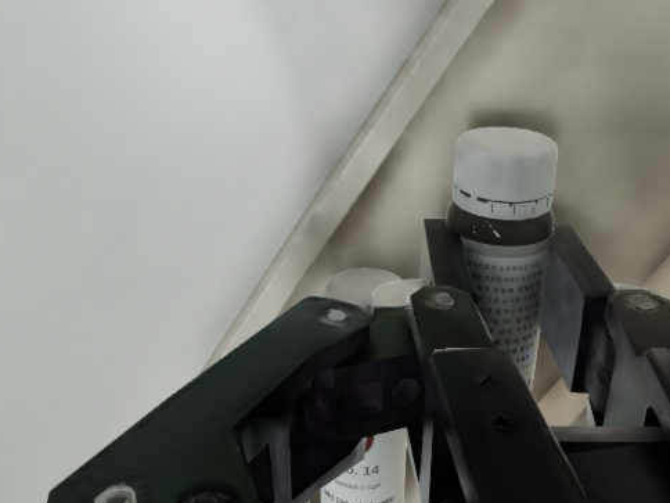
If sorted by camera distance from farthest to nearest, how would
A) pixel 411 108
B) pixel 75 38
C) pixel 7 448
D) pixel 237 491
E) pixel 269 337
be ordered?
pixel 7 448 → pixel 75 38 → pixel 411 108 → pixel 269 337 → pixel 237 491

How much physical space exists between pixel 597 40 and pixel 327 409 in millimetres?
111

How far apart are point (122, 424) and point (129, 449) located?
0.458ft

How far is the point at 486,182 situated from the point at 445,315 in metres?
0.039

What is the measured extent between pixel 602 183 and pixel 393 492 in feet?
0.327

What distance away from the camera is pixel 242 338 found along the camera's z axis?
180mm

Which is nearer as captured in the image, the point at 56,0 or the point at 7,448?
the point at 56,0

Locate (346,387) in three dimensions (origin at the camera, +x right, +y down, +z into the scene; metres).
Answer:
(0.002, 0.022, 0.120)

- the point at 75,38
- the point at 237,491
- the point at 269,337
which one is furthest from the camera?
the point at 75,38

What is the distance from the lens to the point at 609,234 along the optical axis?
195 millimetres

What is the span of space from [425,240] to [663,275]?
0.250ft

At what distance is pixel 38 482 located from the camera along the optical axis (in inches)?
9.20

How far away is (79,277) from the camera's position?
0.672 ft

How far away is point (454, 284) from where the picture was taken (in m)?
0.138

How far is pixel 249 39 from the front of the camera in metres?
0.178

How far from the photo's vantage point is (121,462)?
0.091 m

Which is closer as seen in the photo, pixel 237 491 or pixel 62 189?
pixel 237 491

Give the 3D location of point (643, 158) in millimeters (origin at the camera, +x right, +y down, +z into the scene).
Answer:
(79, -24, 186)

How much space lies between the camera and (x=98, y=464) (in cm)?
9.0

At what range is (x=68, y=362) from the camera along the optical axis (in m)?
0.216

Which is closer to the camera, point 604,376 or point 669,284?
point 604,376

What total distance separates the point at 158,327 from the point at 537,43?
4.93 inches

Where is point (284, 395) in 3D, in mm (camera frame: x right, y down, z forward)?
(-7, 20, 106)
